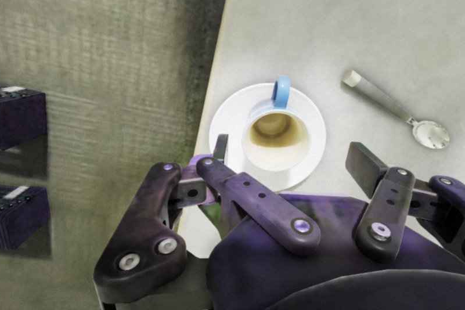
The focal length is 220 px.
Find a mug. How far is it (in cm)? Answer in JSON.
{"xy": [282, 136], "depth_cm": 25.6}
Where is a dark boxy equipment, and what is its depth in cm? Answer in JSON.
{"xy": [11, 223], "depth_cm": 68.6}
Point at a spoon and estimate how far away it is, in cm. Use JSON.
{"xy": [428, 134], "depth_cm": 28.3}
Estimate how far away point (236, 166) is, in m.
0.282
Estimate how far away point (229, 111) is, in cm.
25.7
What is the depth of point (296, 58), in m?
0.249
